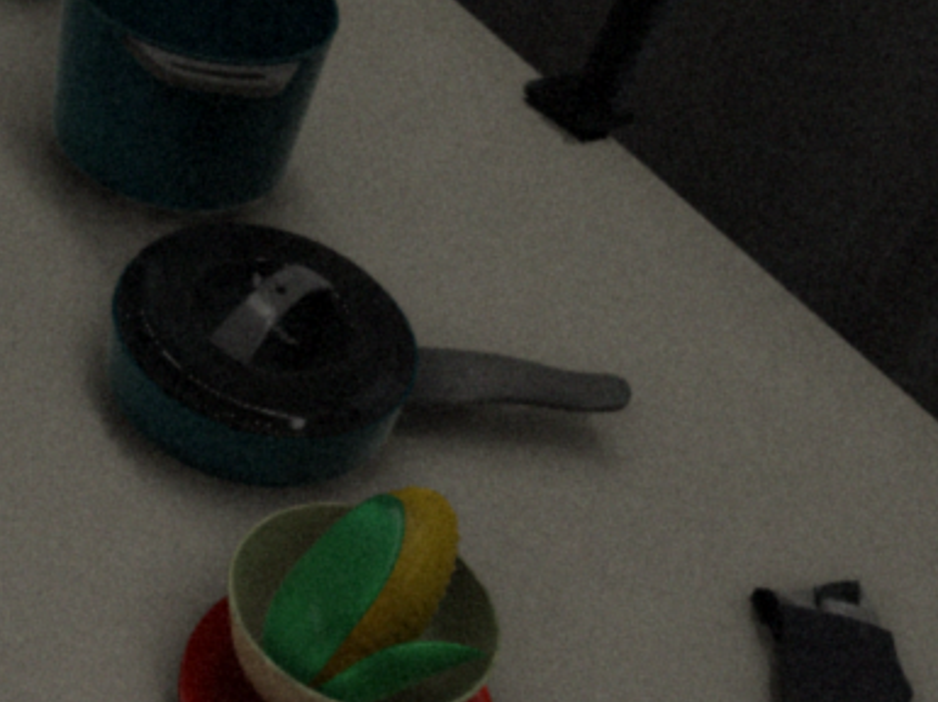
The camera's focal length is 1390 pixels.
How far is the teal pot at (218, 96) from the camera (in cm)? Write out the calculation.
Physical span ≈ 10.6 cm
Edge pixels: (61, 11), (311, 100)
Span in the image = sqrt((311 - 61)^2 + (100 - 11)^2) = 265 px
Distance from the camera = focal length * physical span / span in the image = 1390 * 10.6 / 265 = 55.6 cm
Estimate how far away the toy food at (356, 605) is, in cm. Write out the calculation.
Physical span ≈ 6.0 cm
Edge pixels: (263, 645), (455, 565)
Span in the image = sqrt((455 - 263)^2 + (645 - 565)^2) = 208 px
Distance from the camera = focal length * physical span / span in the image = 1390 * 6.0 / 208 = 40.1 cm
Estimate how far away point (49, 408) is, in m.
0.487
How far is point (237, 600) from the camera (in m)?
0.412
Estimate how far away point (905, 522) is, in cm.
56.3
